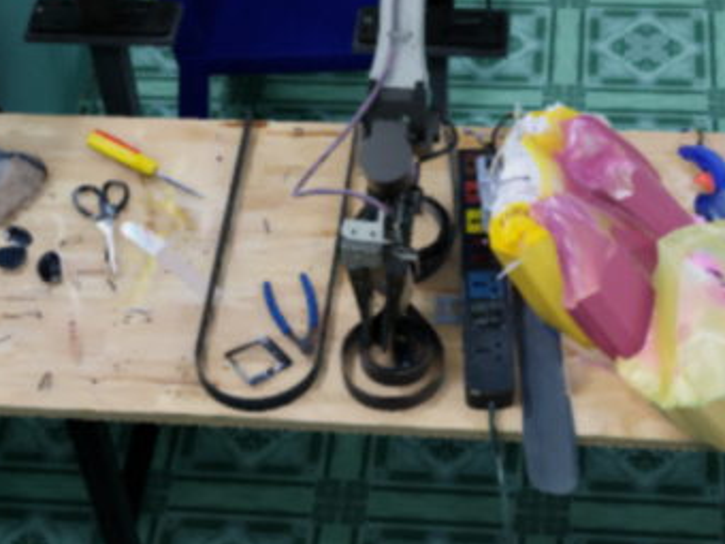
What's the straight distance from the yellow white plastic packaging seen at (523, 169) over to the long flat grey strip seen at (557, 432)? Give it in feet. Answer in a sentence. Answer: From the yellow white plastic packaging seen at (523, 169) to the long flat grey strip seen at (557, 432) it is 1.0 feet.
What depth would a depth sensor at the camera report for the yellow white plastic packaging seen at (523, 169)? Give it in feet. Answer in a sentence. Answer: The camera sees the yellow white plastic packaging seen at (523, 169) at a depth of 6.1 feet.
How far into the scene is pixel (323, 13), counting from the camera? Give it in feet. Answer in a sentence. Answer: Seen from the camera, pixel (323, 13) lies at a depth of 8.9 feet.
